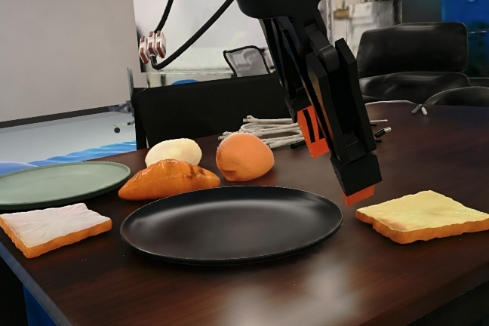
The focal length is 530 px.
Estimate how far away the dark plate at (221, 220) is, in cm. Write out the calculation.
Physical size ≈ 25.0 cm
Opposite edges: (120, 233), (343, 218)
Size in the image = √((343 - 120)² + (233 - 218)²) = 224 px
Distance from the camera = focal length × physical size / size in the image = 530 × 25.0 / 224 = 59.2 cm
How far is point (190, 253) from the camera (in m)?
0.545
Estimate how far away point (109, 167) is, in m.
0.950
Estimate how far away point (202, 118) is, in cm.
135.2
